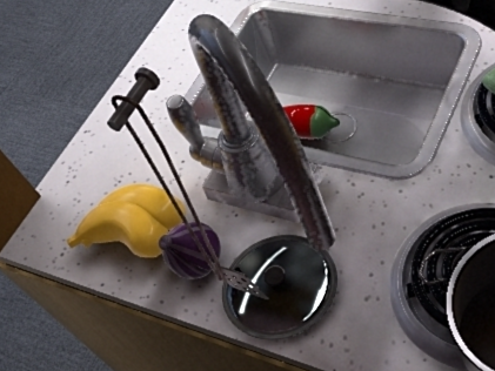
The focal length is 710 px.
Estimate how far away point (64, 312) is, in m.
0.667
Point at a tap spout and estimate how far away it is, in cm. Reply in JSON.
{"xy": [227, 60], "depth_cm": 37.5}
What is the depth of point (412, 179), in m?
0.562
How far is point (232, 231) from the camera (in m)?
0.571
